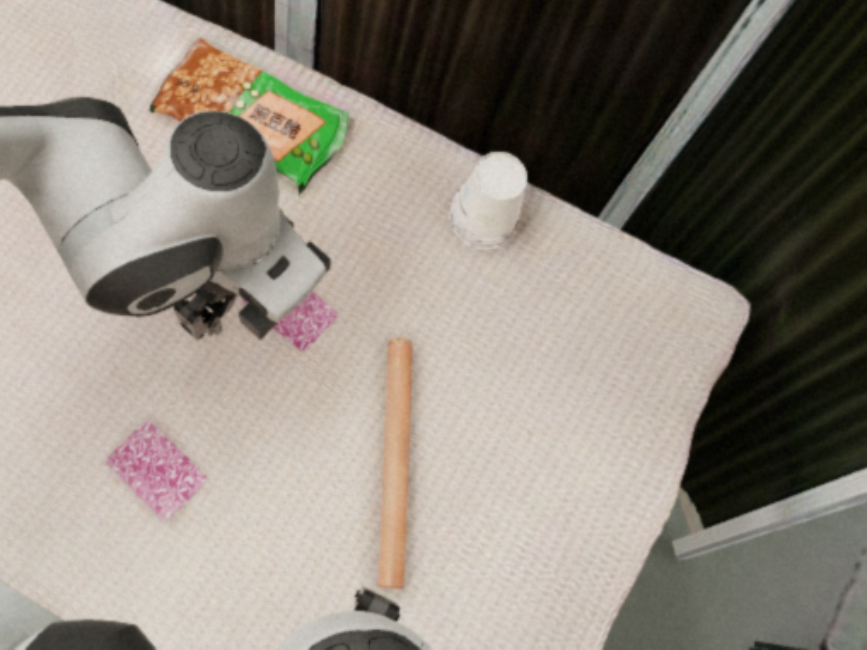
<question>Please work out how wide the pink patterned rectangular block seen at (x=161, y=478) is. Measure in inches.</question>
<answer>2.2 inches</answer>
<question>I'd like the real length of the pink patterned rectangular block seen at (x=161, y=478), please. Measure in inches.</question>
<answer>3.4 inches</answer>
